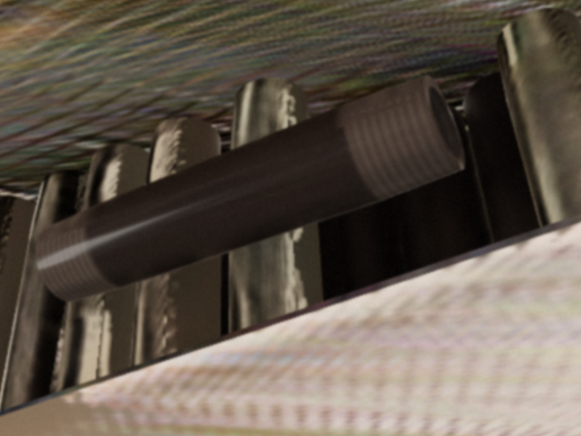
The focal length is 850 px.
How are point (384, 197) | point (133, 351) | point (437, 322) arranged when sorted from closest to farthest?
1. point (437, 322)
2. point (384, 197)
3. point (133, 351)

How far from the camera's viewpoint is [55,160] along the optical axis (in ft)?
0.83

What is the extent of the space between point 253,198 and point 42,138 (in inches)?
3.88

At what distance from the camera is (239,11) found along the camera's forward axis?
0.690 feet

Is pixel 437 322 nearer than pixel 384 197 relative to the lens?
Yes

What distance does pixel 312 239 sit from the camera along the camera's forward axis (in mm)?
194

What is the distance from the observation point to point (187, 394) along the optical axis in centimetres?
12.0

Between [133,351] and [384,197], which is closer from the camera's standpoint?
[384,197]

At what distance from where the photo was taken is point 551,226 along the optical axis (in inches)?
3.47

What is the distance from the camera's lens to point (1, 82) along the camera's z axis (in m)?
0.22

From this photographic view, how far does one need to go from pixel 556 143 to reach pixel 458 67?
5.5 cm

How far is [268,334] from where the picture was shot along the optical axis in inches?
4.14

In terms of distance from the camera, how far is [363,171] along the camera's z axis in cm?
16.5

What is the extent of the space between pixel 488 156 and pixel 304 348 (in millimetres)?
117

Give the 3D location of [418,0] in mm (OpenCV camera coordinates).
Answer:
(31, -53, 212)

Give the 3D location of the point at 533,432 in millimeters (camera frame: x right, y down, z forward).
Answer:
(34, 31, 131)

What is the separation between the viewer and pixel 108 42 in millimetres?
216

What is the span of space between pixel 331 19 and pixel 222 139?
0.05 m

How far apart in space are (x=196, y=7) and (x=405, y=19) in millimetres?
52

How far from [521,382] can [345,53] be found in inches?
4.97

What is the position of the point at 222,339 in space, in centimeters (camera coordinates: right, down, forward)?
(-0.9, 1.5, 10.7)

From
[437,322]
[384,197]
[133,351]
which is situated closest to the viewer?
[437,322]
